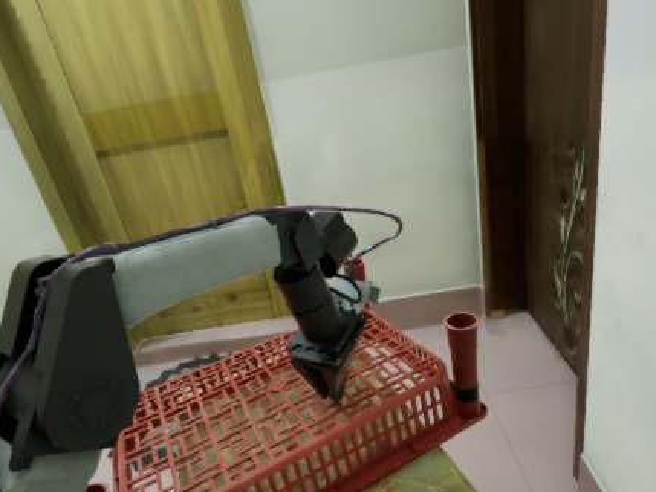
[request] Find the depth of the spot at (81, 387). Answer in metres.
[reply] 0.291 m
[request] How far apart, point to point, are the spot at (314, 2) and the red leg at pixel (467, 324)? Answer in metres.
[reply] 1.274 m
[request] Looking at this photo, what's the depth of the red leg at pixel (467, 324)? Answer in metres.
[reply] 0.601 m
[request] If you measured from the camera, how much farther would the spot at (447, 43) be than the spot at (289, 278)? Answer in metres.
[reply] 0.979 m
[request] At what distance from the camera does the spot at (344, 38) appear? Answer in metres.
[reply] 1.500 m
